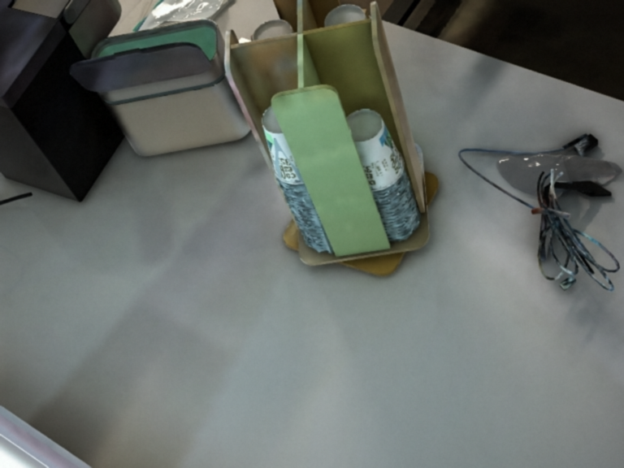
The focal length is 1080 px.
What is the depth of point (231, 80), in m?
1.541
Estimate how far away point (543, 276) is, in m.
1.698
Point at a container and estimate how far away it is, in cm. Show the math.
Position in the image: (183, 97)
Opposite edges: (145, 30), (170, 151)
Apparent size = √((170 − 145)² + (151 − 30)²) = 124 px
Physical size ≈ 24.1 cm
Distance = focal length × physical size ÷ apparent size = 1080 × 24.1 ÷ 124 = 209.9 cm
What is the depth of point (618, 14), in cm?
313.7
